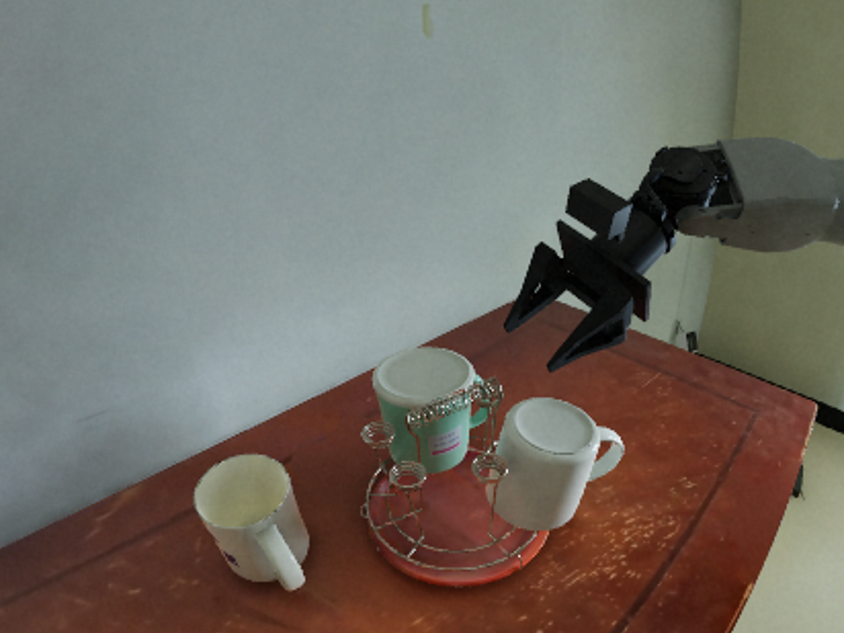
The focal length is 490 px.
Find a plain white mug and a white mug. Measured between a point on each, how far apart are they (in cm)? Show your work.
Plain white mug: pixel (550, 431), depth: about 40.0 cm
White mug: pixel (250, 511), depth: about 42.9 cm
Gap across the image: about 30.9 cm
Depth gap = 42.9 - 40.0 = 2.9 cm
Total distance = sqrt(gap across the image^2 + depth gap^2) = sqrt(30.9^2 + 2.9^2) = 31.0 cm
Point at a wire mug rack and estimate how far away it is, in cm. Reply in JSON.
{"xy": [449, 547], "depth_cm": 42.6}
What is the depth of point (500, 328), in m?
0.814
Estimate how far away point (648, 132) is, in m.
1.113
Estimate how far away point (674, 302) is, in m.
1.641
